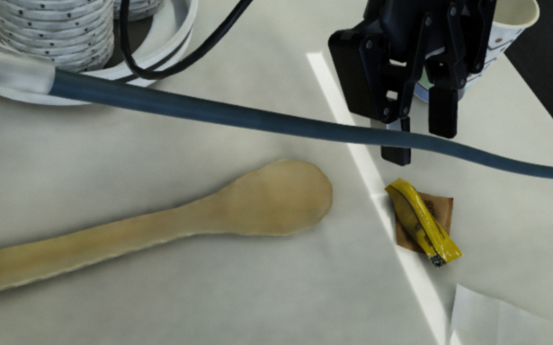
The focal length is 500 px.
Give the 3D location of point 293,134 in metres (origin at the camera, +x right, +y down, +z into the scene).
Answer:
(0.007, -0.017, 0.220)

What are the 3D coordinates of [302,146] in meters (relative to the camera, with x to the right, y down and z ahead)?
(0.023, -0.022, 0.439)

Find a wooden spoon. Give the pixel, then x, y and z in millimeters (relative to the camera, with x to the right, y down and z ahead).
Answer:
(236,207), at (-30, 26, 383)

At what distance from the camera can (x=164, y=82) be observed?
0.45 metres

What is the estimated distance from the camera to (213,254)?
36.3 cm

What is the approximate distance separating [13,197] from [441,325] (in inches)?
12.59

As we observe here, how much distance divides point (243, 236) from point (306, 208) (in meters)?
0.06

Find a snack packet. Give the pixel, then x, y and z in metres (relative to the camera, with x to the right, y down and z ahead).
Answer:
(429, 239), at (0.119, 0.052, 0.392)

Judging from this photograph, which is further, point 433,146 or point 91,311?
point 91,311

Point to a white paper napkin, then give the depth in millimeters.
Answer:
[503, 320], 377 millimeters

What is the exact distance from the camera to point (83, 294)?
0.33 metres

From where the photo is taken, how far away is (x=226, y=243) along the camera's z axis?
14.56 inches

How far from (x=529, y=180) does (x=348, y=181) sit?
0.598 ft

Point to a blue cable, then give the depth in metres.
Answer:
(128, 93), 0.168 metres

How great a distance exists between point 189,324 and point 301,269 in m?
0.09

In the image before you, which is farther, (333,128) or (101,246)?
(101,246)

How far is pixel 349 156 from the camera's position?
0.44 metres

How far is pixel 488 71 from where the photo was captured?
55.9 centimetres

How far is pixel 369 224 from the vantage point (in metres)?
0.41

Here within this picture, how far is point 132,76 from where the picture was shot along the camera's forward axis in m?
0.41

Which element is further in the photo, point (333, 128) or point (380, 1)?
point (380, 1)
